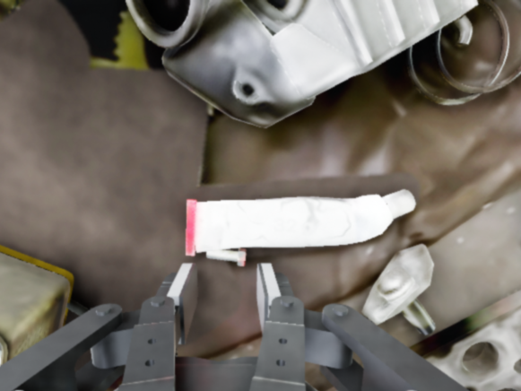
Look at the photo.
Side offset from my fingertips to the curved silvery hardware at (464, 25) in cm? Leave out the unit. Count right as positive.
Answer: +10.3
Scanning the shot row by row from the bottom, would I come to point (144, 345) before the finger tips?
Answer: yes
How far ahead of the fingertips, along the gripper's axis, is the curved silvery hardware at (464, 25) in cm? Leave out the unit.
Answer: 0.7
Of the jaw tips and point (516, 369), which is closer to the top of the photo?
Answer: the jaw tips
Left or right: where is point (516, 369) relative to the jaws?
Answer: right
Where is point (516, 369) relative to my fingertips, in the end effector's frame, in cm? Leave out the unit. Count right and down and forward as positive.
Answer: (+16.4, +5.5, +0.7)
